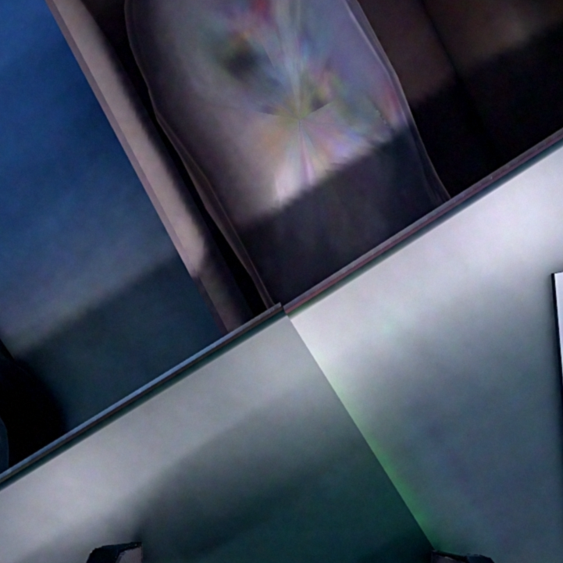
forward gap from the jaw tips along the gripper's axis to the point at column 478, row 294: 0.6 centimetres.
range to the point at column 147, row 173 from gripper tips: 37.1 centimetres.
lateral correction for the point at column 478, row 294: Right.
